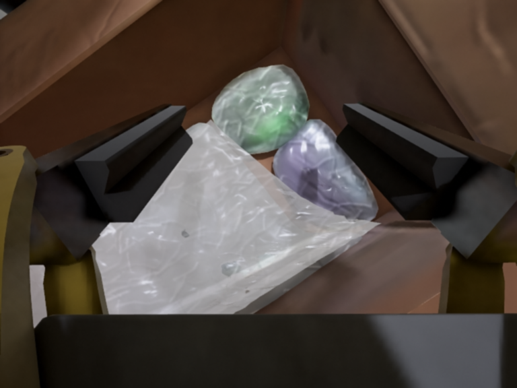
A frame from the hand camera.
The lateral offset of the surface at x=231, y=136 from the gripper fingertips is one inch to the left.
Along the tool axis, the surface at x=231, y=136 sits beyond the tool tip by two inches.
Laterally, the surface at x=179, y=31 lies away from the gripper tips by two inches to the left.
